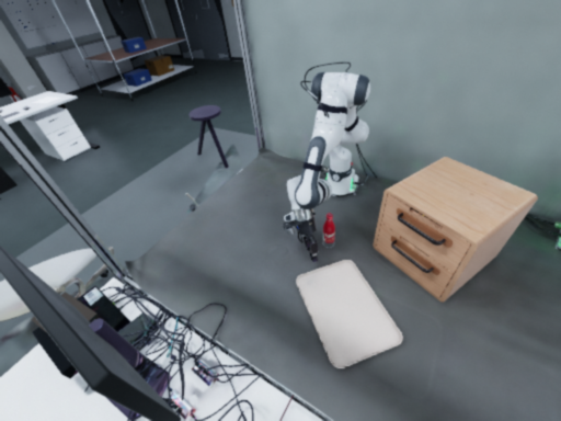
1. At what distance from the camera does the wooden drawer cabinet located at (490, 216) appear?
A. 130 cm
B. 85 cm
B
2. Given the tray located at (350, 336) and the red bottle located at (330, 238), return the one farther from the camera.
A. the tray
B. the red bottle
B
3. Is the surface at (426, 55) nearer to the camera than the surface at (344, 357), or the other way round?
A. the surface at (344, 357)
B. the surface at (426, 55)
A
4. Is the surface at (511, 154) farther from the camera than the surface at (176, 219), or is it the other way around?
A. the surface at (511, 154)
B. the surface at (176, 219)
B
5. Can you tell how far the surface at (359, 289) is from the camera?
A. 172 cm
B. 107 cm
B
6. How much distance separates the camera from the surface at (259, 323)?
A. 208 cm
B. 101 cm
B
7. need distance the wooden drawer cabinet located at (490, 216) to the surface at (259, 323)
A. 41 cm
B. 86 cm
B
